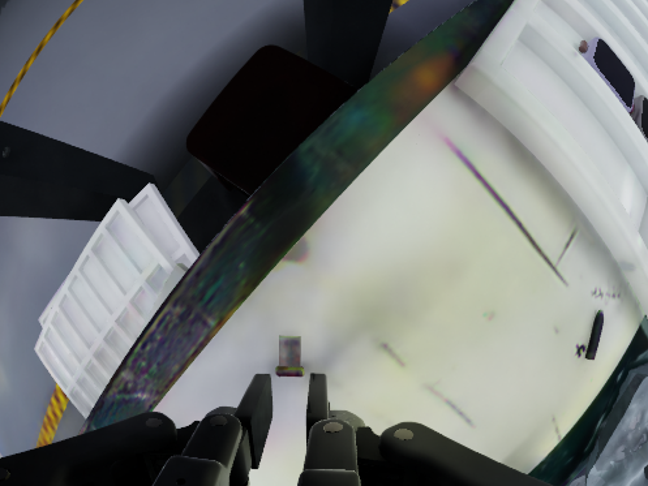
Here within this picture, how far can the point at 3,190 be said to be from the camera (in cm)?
31.9

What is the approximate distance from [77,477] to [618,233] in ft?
0.82

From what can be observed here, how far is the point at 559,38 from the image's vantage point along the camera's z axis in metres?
0.11

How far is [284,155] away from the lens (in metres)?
0.52

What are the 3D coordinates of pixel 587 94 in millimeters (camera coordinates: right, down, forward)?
(160, -95, 117)

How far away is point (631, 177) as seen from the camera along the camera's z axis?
0.12 meters

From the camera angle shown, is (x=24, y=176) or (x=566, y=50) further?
(x=24, y=176)

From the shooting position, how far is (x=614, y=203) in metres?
0.11

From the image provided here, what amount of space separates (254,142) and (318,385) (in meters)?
0.50

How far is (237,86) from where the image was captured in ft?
1.70

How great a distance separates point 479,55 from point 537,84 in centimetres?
5.2

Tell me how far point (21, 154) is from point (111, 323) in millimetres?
412

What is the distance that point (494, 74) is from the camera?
0.357 ft

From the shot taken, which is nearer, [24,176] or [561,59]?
[561,59]

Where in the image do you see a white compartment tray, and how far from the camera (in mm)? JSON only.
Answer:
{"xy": [630, 209], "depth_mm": 124}

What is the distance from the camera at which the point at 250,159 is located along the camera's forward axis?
0.52 m

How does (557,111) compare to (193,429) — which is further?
(557,111)

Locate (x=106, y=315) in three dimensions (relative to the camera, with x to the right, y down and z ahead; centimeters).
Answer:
(-48.1, 15.2, 52.4)
